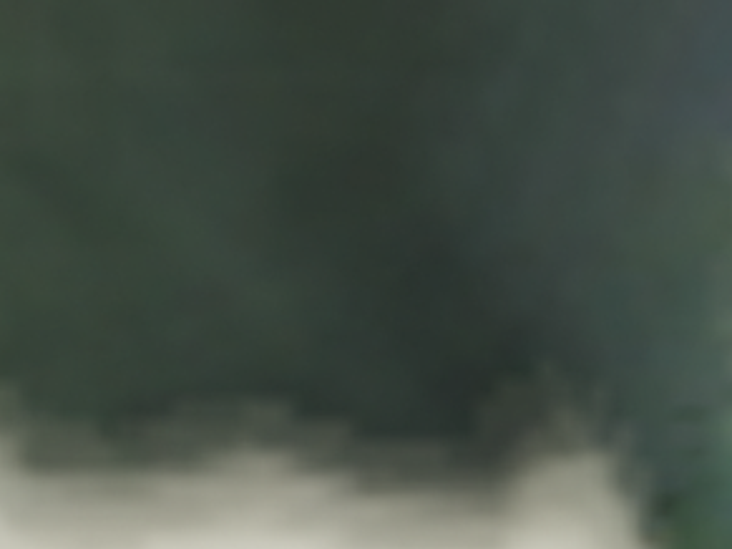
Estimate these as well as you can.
Q: How far is the point at [277, 542] to the point at [49, 220]?
A) 0.01 m
B) 0.02 m
A: B) 0.02 m
Q: Estimate the distance between the camera and the point at [132, 459].
A) 0.12 m
B) 0.06 m
A: B) 0.06 m
Q: What's the depth of the point at [403, 532] in this frame?
A) 0.02 m
B) 0.04 m
C) 0.07 m
D) 0.01 m
A: C) 0.07 m
Q: Depth of the point at [277, 542] from the viewer?
A) 0.07 m
B) 0.10 m
A: A) 0.07 m
Q: What is the distance between the camera and the point at [49, 220]?
A) 0.10 m
B) 0.01 m
C) 0.03 m
D) 0.05 m
A: D) 0.05 m
